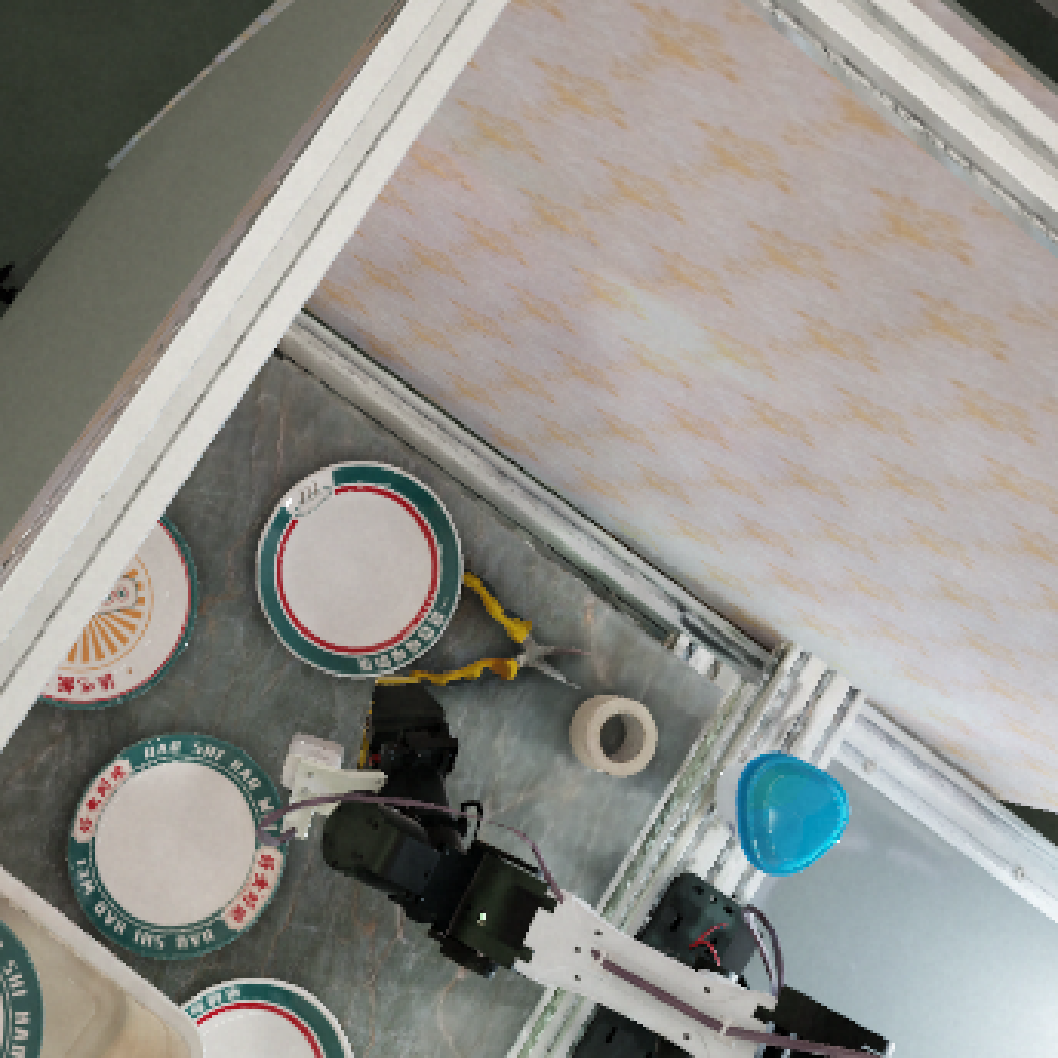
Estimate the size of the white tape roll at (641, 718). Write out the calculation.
Actual span ≈ 7.6 cm
Opposite edges: (569, 735), (657, 735)
Span in the image = 657 - 569 = 88 px
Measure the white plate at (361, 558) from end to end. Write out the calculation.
Actual span ≈ 17.9 cm
Opposite edges: (358, 462), (358, 676)
Span in the image = 676 - 462 = 214 px
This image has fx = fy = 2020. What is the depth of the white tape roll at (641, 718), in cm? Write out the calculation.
Depth = focal length · actual span / span in the image = 2020 · 7.6 / 88 = 174.5 cm
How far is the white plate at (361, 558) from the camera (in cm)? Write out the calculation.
Depth = focal length · actual span / span in the image = 2020 · 17.9 / 214 = 169.0 cm
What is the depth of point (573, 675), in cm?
176.9
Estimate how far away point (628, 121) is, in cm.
103.0
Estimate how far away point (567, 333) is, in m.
1.43
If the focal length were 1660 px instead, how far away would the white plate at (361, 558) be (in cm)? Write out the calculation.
Depth = focal length · actual span / span in the image = 1660 · 17.9 / 214 = 138.9 cm
